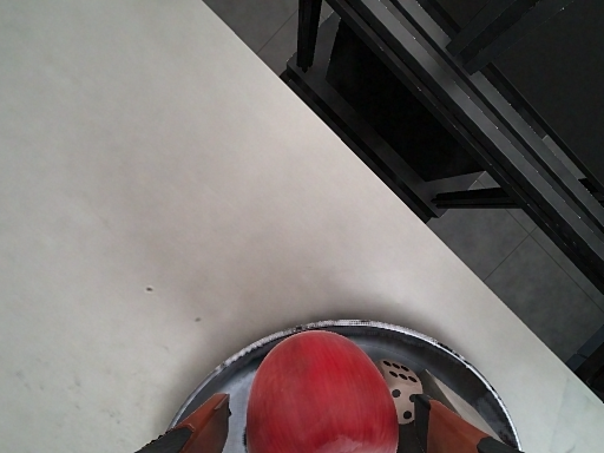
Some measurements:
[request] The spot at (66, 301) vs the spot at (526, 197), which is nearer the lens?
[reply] the spot at (66, 301)
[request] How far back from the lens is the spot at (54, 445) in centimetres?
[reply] approximately 17.6 cm
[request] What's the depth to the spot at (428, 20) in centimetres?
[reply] approximately 18.8 cm
